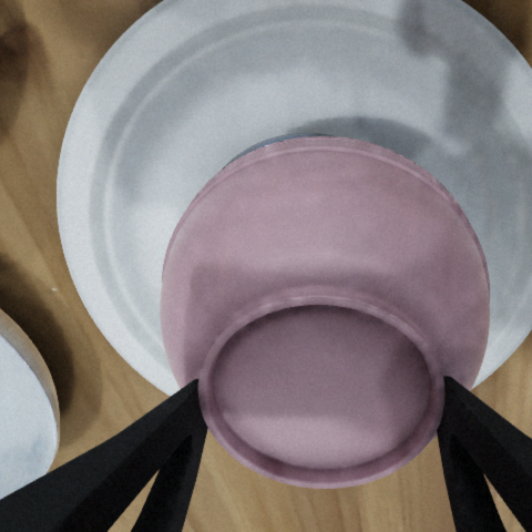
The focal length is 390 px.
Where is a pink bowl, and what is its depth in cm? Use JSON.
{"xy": [364, 255], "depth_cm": 9.7}
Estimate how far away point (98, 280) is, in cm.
18.7
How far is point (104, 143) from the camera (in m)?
0.161
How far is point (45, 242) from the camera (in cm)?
20.0
